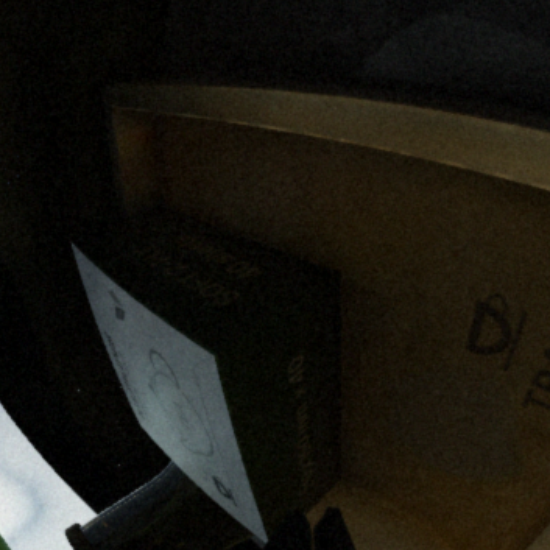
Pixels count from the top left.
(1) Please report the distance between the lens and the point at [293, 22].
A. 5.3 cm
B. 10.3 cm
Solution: B. 10.3 cm
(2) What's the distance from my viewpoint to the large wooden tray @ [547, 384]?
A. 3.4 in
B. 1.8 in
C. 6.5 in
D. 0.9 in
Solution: A. 3.4 in
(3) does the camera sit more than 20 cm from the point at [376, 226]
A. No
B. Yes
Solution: A. No
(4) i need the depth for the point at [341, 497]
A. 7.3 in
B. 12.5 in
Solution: A. 7.3 in
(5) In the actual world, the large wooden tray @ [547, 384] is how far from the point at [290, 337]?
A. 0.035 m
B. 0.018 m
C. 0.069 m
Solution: C. 0.069 m
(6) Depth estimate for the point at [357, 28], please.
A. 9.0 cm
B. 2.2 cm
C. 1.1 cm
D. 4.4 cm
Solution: A. 9.0 cm
